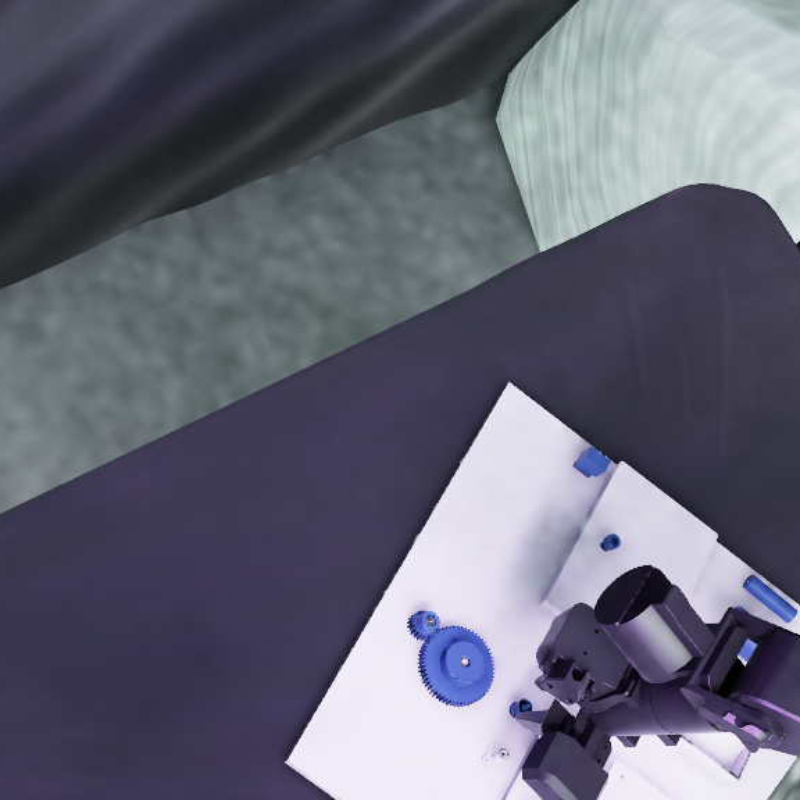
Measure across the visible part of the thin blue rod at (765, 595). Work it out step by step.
Real size ≈ 5.2 cm
Edges: (745, 579), (794, 618)
Size in the image = √((794 - 745)² + (618 - 579)²) = 63 px
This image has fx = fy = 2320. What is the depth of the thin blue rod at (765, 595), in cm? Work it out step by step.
Depth = focal length · real size / size in the image = 2320 · 5.2 / 63 = 191.5 cm
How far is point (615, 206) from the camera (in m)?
2.770
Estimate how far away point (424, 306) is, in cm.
282.5
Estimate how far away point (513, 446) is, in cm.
188.6
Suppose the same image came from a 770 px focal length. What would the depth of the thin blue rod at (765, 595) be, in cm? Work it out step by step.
Depth = focal length · real size / size in the image = 770 · 5.2 / 63 = 63.6 cm
